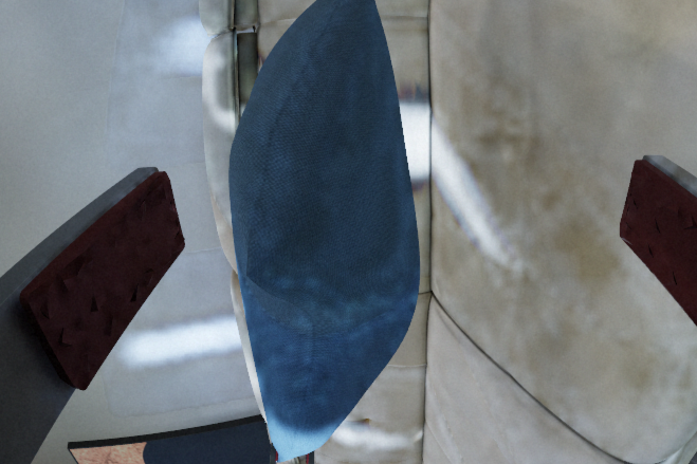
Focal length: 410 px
Prompt: Please report the distance between the fingertips and the blue cushion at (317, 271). (Unit: millimeters) Reply in plain English.
Response: The blue cushion is located 102 mm from the end effector's fingertips.

Prompt: How far does point (348, 135) lie from the point of view of this shot in millimeters? Reply in plain English.
Response: Point (348, 135) has a depth from the camera of 237 mm.

Prompt: Moving forward 86 mm along where it's aimed, does the hand stay short of point (263, 127)?
Response: yes

Prompt: From the wrist camera, does point (348, 135) show up left or right of the gripper? Reply in plain English.
Response: From the hand's current position, point (348, 135) is to the left.

